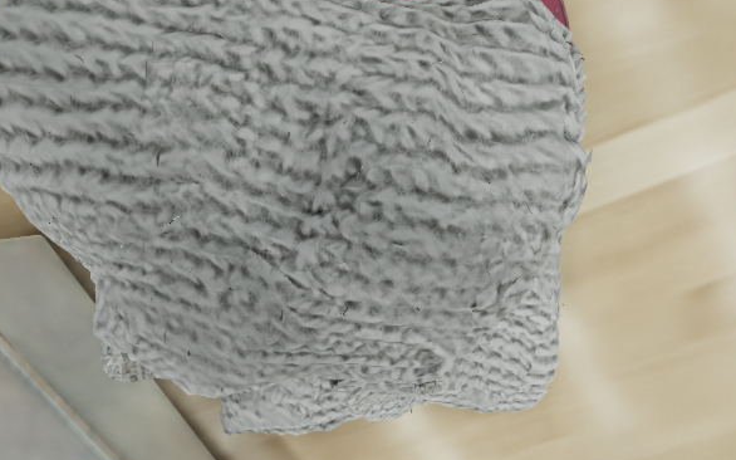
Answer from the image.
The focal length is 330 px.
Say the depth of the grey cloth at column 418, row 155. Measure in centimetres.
6.5cm
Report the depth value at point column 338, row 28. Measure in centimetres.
7.0cm
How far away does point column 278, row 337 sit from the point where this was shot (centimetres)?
7.9cm
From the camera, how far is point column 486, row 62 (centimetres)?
6.8cm
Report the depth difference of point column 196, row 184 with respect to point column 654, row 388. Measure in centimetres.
-9.2cm
